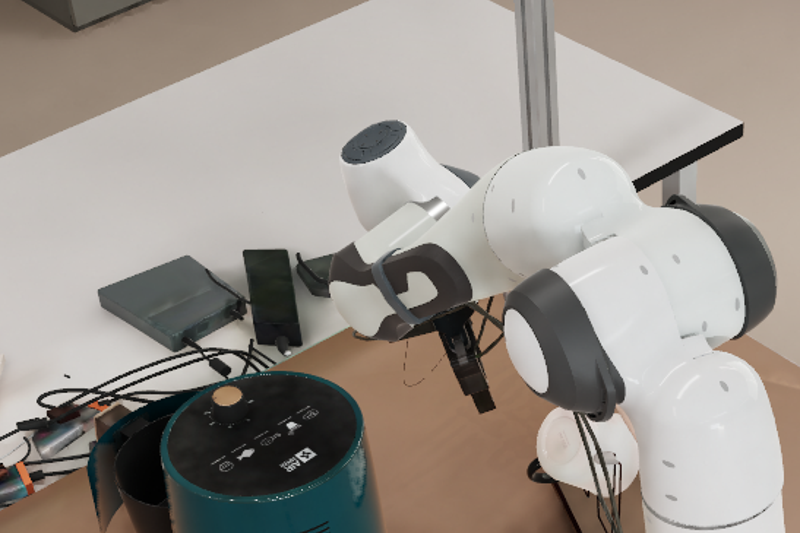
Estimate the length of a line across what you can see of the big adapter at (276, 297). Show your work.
Real span ≈ 6.2 cm
Edge pixels: (250, 301), (295, 295)
Span in pixels = √((295 − 250)² + (301 − 295)²) = 45 px
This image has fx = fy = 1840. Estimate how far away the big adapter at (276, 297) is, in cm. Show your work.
Depth = focal length × real span / span in pixels = 1840 × 6.2 / 45 = 253.5 cm
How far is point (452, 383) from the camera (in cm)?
240.2
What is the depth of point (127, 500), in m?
2.06
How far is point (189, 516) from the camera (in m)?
1.90
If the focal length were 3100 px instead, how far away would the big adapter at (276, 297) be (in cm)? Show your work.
Depth = focal length × real span / span in pixels = 3100 × 6.2 / 45 = 427.1 cm
